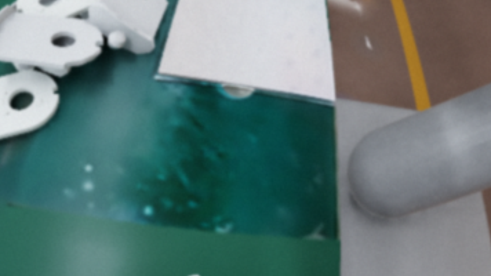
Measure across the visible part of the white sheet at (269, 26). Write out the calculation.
Physical size ≈ 13.5 cm
Edge pixels: (175, 11), (329, 36)
Size in the image = sqrt((329 - 175)^2 + (36 - 11)^2) = 156 px
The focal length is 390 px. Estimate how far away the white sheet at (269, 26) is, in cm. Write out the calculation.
Distance = focal length * physical size / size in the image = 390 * 13.5 / 156 = 33.8 cm
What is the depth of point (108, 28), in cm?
26.6
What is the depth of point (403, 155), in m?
0.609
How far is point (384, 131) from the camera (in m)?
0.666
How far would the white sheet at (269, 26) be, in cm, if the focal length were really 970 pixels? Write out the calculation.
Distance = focal length * physical size / size in the image = 970 * 13.5 / 156 = 83.9 cm
